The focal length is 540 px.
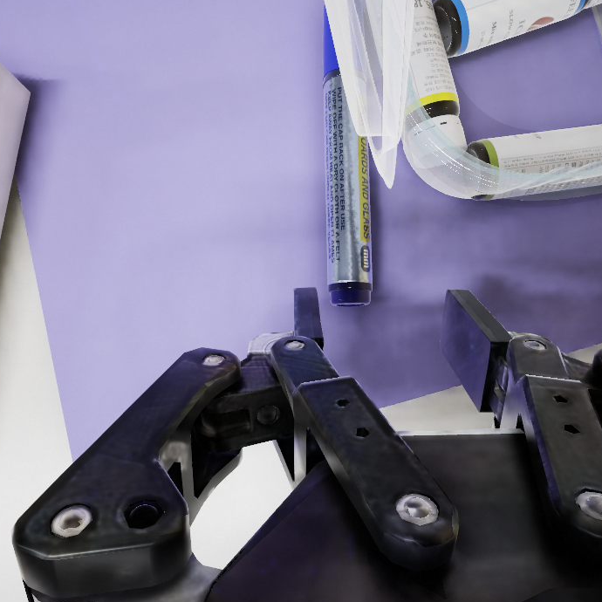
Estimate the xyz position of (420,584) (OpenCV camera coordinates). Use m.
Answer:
(0.016, 0.037, 0.070)

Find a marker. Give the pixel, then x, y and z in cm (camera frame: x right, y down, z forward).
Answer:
[348,205], at (1.8, -3.6, 20.4)

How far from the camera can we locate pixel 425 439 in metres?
0.097

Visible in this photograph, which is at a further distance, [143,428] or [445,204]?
[445,204]

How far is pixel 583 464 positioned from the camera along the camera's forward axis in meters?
0.082

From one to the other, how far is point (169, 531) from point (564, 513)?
0.054 metres

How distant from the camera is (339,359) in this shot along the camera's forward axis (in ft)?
0.703

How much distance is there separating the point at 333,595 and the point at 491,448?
42 mm

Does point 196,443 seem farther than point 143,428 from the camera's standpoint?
Yes

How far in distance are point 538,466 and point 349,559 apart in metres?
0.035

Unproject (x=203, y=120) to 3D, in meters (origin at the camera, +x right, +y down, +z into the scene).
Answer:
(-0.041, -0.076, 0.226)

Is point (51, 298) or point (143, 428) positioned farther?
point (51, 298)

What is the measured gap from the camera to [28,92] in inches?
8.68

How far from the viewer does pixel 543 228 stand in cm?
22.4

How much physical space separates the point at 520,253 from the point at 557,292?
0.022 m

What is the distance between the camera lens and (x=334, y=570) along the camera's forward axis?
0.234ft

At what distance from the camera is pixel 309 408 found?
0.096 meters

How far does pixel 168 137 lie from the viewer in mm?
224
